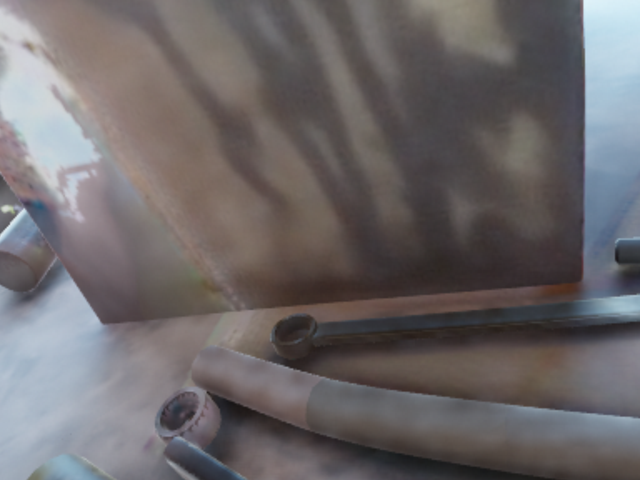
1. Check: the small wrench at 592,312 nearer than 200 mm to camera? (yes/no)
yes
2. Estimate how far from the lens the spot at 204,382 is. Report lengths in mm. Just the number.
120
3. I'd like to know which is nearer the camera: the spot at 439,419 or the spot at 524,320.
spot at 439,419
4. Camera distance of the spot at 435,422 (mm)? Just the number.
90
